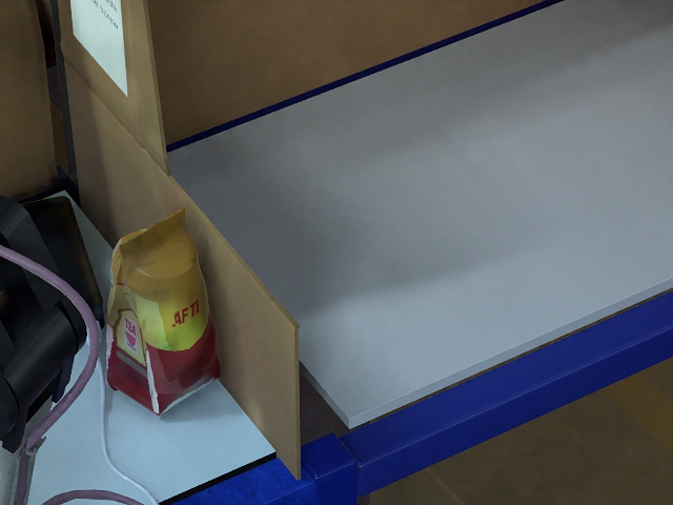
Judging by eye, the snack bag at [164, 306] is 217 centimeters from the camera.
In camera coordinates, the white cable at [103, 396] has a depth of 226 centimeters.
The spot at pixel [154, 329] is at a depth of 218 centimeters.
In this photo, of the spot at pixel [474, 480] and the spot at pixel [501, 260], the one closer to the camera is the spot at pixel [501, 260].
The snack bag at [164, 306] and the white cable at [103, 396] are 13 centimeters apart.
The camera sees the spot at pixel [515, 187] at a depth of 246 centimeters.
